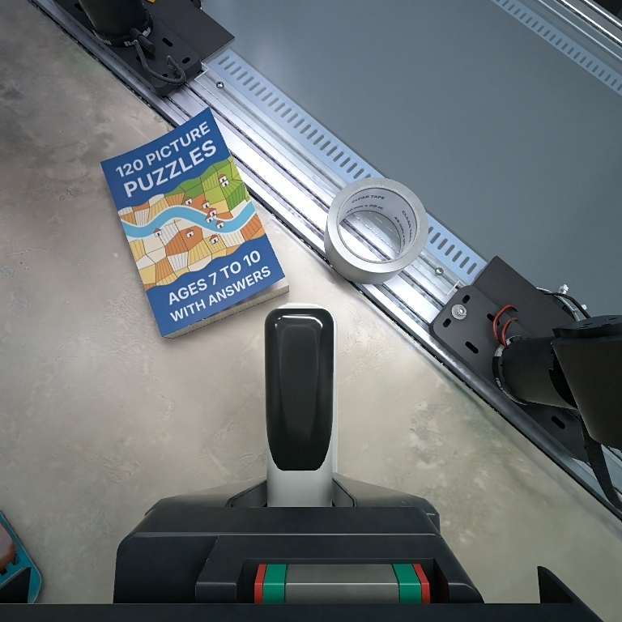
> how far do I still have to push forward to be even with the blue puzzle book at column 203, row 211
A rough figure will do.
about 4 inches
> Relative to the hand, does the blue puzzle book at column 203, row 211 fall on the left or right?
left
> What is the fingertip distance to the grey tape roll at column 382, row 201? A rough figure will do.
about 11 inches
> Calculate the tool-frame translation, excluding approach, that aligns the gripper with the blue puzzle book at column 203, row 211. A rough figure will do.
left: 4 inches and up: 8 inches
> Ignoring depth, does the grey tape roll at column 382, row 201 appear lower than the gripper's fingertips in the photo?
no
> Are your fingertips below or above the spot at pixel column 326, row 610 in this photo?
above
